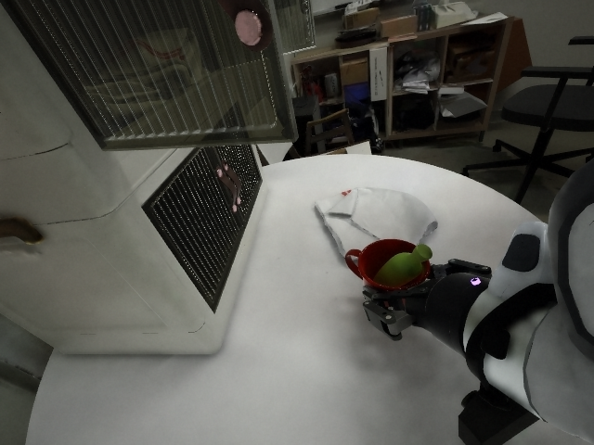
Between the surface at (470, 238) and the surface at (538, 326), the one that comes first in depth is the surface at (538, 326).
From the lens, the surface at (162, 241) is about 31.0 centimeters away.
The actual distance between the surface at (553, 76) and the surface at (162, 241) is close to 162.7 centimeters.
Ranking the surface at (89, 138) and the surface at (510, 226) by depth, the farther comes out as the surface at (510, 226).
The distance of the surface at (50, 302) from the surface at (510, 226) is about 74.1 centimeters.
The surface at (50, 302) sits 35.5 centimeters from the camera.
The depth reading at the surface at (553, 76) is 113.7 centimeters.
